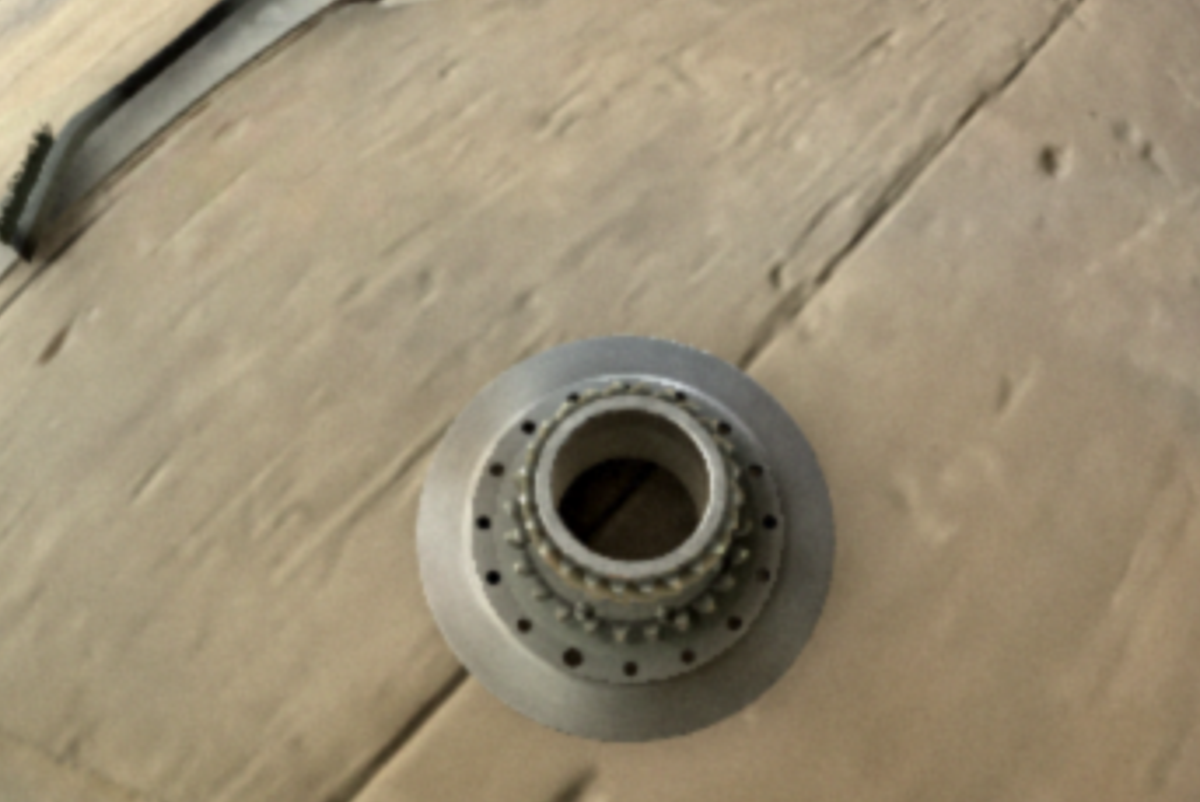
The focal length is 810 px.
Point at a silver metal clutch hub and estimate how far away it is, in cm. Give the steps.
Pixel: (785, 488)
Endpoints: (416, 539), (835, 539)
Size in the image = 835 - 416 = 419 px
True size ≈ 10.9 cm
Distance = focal length × true size / size in the image = 810 × 10.9 / 419 = 21.1 cm
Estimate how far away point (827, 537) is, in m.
0.209
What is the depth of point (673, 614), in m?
0.183
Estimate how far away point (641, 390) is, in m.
0.177
